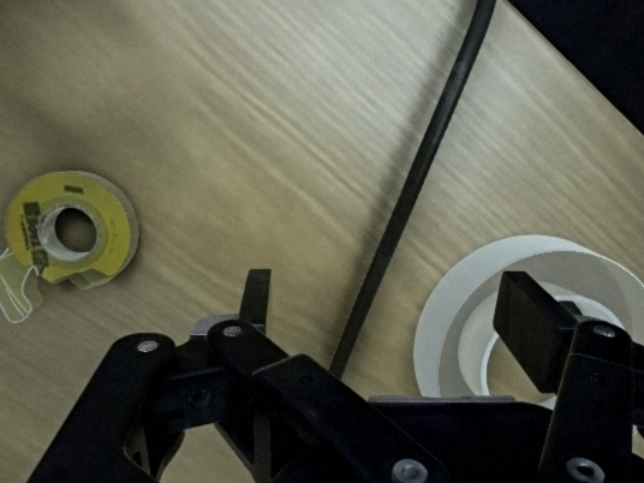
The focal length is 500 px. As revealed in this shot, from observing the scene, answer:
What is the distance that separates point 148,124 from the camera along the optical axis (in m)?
0.24

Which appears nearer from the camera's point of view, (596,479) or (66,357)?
(596,479)

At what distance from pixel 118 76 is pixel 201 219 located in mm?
76

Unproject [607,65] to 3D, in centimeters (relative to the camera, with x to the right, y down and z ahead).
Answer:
(58.6, -35.9, 106.2)

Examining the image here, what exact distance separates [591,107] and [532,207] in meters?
0.06

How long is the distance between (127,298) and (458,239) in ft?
0.58

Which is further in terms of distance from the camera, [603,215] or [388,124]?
[603,215]

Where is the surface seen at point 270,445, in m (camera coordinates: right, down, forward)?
(-0.010, 0.040, 0.095)

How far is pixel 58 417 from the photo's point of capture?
25.8 centimetres

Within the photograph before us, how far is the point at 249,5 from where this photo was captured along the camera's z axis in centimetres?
24.0

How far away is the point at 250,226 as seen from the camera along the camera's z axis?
25.5 centimetres

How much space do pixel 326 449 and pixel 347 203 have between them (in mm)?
190

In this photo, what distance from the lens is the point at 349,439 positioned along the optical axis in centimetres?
7.7

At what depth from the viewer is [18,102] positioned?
0.23m

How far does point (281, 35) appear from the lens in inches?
9.59

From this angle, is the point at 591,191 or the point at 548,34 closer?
the point at 591,191

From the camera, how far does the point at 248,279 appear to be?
148 mm
